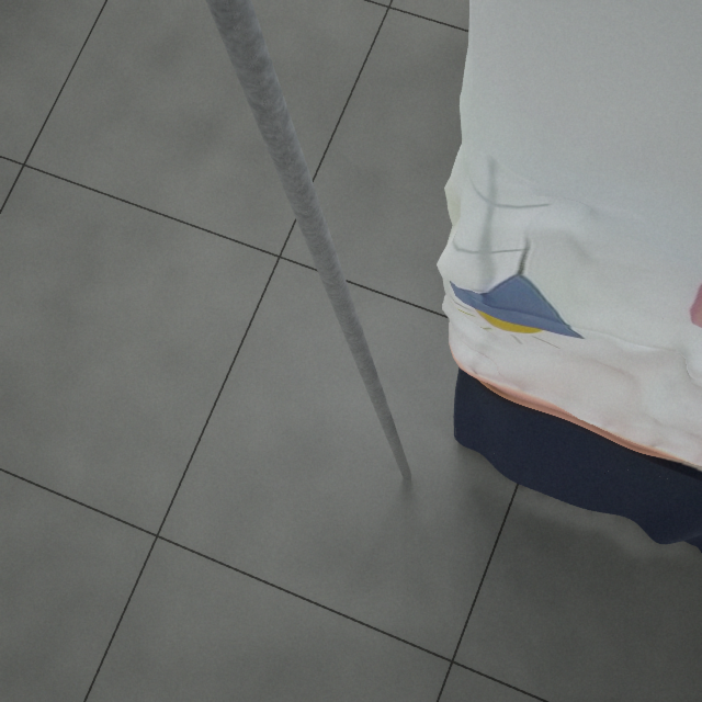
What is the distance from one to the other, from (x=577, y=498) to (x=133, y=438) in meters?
0.857

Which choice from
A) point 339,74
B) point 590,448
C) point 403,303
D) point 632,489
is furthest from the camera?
point 339,74

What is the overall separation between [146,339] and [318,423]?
0.393m

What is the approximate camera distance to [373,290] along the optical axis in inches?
79.20

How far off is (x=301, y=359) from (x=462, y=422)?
0.457 m

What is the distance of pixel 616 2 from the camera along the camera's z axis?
45.0 cm

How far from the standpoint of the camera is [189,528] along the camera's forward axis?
76.09 inches

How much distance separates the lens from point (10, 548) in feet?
6.423

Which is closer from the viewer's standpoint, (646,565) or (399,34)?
(646,565)

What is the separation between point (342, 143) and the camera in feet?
6.881

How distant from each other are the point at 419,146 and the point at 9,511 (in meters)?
1.095

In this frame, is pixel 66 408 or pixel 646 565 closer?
pixel 646 565

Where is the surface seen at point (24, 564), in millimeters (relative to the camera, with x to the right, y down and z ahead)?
(-627, 410, 1948)

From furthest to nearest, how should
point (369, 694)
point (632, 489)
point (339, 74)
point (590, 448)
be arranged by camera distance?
1. point (339, 74)
2. point (369, 694)
3. point (632, 489)
4. point (590, 448)

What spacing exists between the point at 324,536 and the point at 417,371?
36.3 cm

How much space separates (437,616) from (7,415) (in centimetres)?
93.4

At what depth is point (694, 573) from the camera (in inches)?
71.67

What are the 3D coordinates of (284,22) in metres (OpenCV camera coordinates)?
(-0.143, -0.707, 2.181)

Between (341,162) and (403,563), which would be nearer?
(403,563)

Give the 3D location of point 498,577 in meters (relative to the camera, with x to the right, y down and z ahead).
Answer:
(0.270, 0.414, 1.853)

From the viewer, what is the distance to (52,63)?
2.214 m

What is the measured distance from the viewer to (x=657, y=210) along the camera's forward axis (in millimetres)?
632

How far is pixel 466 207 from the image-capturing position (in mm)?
757
